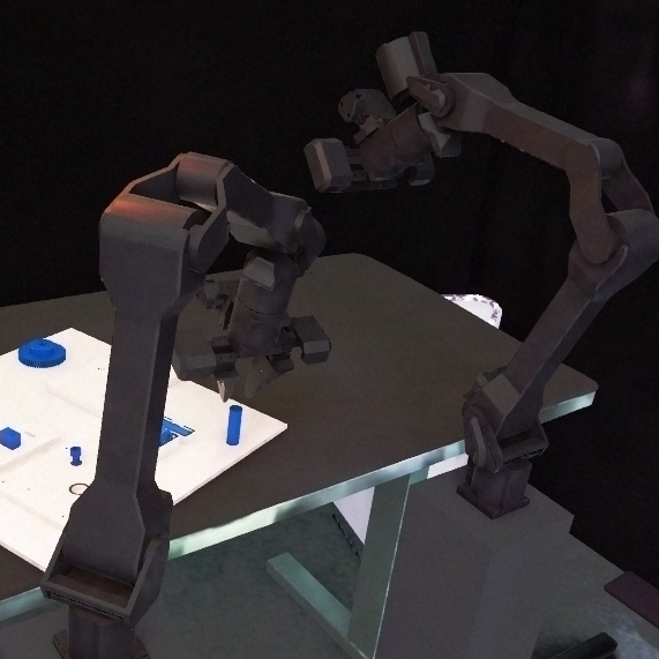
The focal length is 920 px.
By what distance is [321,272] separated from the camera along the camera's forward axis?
1.687 meters

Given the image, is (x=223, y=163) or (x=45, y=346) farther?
(x=45, y=346)

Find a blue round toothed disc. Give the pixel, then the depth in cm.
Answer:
(27, 357), 122.8 cm

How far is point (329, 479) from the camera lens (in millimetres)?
1089

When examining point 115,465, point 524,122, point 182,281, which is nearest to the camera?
point 182,281

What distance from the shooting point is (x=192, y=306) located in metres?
1.482

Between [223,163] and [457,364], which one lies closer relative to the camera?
[223,163]

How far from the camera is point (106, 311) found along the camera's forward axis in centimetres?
142.6

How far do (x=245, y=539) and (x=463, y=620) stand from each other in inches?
46.29

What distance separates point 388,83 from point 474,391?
371 mm

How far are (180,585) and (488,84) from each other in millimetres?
1390

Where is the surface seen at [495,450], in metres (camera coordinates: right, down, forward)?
(0.185, 0.135, 1.022)

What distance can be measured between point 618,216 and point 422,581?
0.505 m

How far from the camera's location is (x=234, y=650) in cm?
185.2

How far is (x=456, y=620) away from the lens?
3.530ft

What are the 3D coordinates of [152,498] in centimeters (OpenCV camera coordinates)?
(-14.6, 14.0, 76.0)

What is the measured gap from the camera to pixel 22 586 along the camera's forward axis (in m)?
0.862

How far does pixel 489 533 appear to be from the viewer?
3.397 feet
